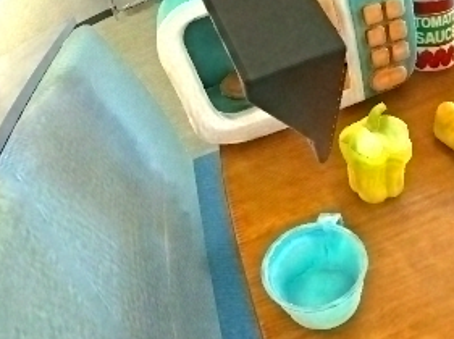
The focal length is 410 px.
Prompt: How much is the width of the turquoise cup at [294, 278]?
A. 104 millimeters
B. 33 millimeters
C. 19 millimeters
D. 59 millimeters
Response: D

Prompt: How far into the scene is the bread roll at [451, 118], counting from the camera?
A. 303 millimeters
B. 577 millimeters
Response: A

